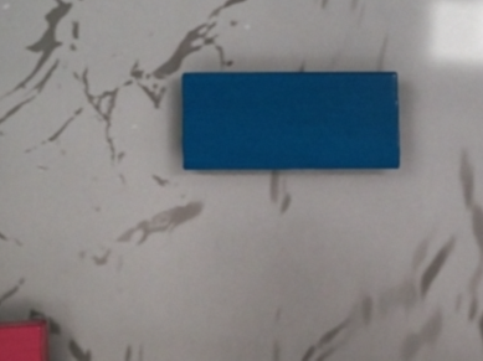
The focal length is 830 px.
How wide is the blue domino at (215, 114), for grasping purposes? (in millimeters) Leave out the unit. 20
What's your best estimate of how long the blue domino at (215, 114) is? (in millimeters) Leave out the unit. 43
